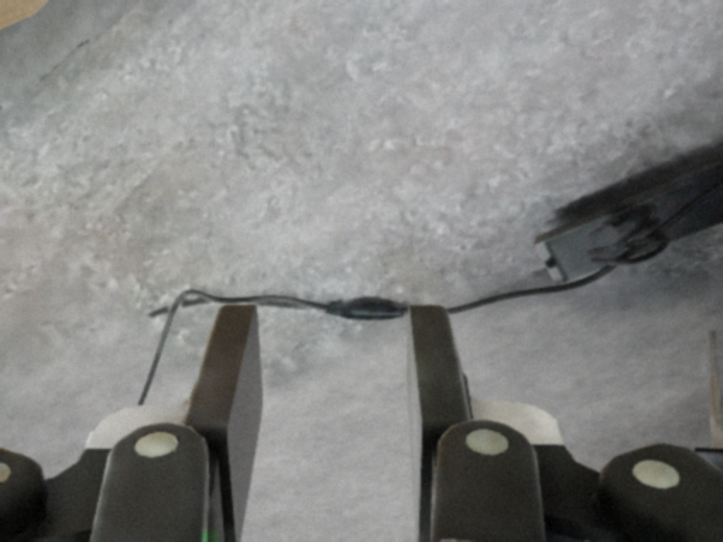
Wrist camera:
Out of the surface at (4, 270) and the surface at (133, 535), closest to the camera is the surface at (133, 535).
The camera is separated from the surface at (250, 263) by one hundred thirty-three centimetres.
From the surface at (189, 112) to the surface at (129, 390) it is fifty-seven centimetres.
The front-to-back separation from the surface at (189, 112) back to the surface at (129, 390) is thirty-three centimetres.
